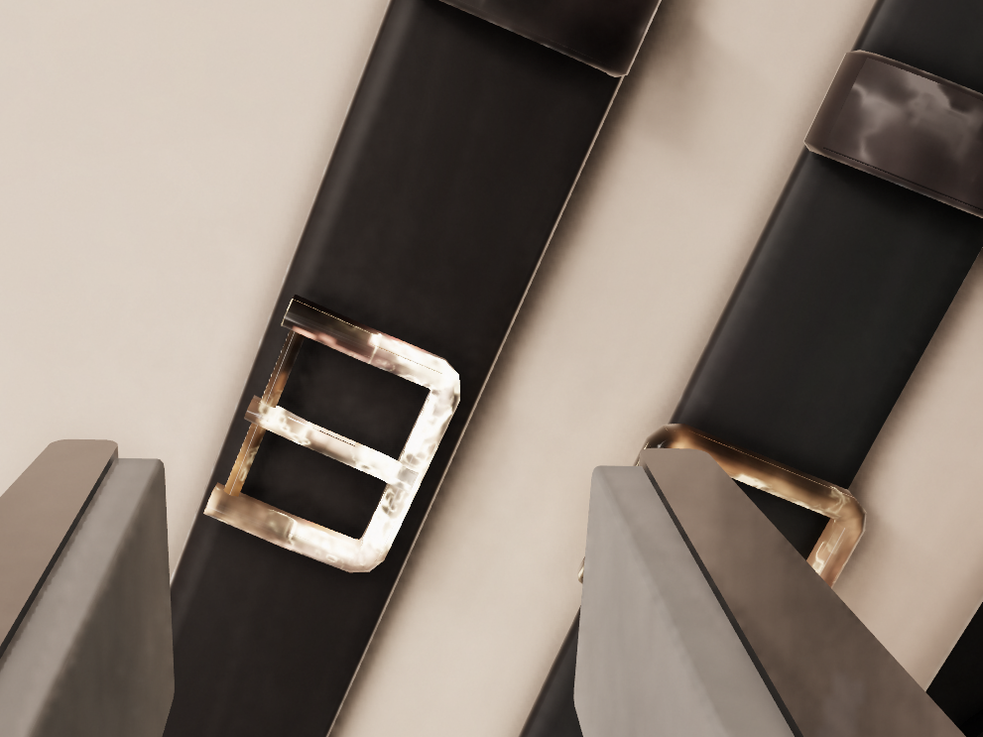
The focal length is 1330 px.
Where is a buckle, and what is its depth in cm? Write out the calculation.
Pixel: (408, 470)
Endpoints: (289, 550), (382, 333)
Size in pixels = √((382 − 289)² + (550 − 333)²) = 236 px
Actual size ≈ 2.4 cm
Depth = focal length × actual size ÷ size in pixels = 1330 × 2.4 ÷ 236 = 13.5 cm
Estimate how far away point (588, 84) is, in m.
0.120
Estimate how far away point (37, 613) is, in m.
0.063
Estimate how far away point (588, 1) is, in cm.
11.1
